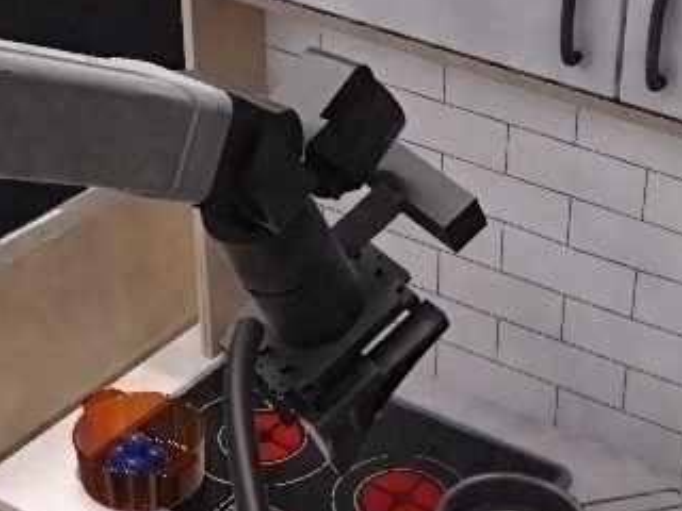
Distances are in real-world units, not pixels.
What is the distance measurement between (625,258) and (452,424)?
18.2 cm

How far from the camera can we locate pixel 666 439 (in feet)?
3.86

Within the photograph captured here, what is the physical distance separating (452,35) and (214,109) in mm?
258

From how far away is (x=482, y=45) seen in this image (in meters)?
1.05

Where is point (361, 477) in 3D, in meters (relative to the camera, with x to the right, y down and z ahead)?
(0.013, 0.147, 1.180)

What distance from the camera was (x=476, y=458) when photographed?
1.20 m

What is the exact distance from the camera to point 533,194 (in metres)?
1.15

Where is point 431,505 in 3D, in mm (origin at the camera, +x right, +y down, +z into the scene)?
(59, 162, 1155)

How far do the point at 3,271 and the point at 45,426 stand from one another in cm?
13.9

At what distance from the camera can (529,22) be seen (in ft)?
3.34

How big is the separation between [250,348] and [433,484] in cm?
51.1

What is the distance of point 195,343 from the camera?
132.0cm

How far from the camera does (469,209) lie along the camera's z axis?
985 millimetres

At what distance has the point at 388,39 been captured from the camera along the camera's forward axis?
1.09m

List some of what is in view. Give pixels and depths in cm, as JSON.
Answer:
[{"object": "clear amber toy casserole", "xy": [186, 448], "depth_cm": 120.3}, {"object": "silver metal pan", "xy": [518, 505], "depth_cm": 114.4}]
